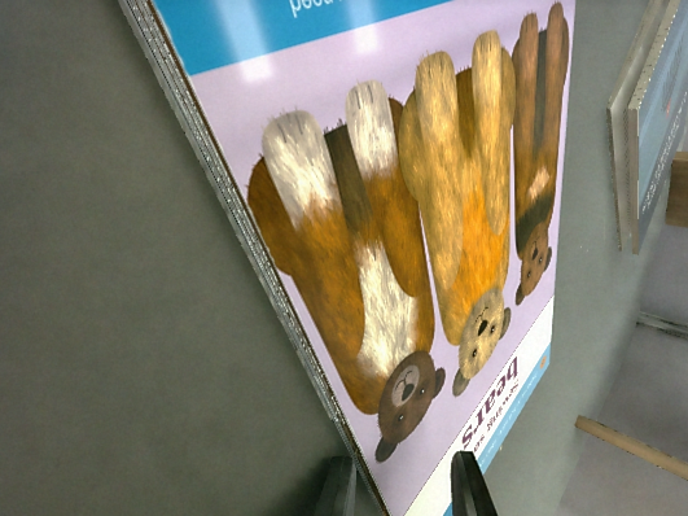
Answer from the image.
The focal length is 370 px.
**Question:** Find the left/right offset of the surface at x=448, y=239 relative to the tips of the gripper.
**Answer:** Close to 15 millimetres to the right.

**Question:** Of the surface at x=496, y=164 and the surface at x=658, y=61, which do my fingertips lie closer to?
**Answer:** That would be the surface at x=496, y=164.

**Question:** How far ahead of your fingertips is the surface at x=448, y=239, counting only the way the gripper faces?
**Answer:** Something like 28 millimetres.

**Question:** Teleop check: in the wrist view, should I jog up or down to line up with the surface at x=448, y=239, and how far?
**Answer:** Moving 70 millimetres up aligns it.

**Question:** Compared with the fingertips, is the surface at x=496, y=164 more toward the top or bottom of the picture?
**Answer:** The surface at x=496, y=164 is closer to the top edge than the fingertips.

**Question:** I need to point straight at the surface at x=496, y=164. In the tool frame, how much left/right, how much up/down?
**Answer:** Move the gripper 33 millimetres to the right and 90 millimetres up.

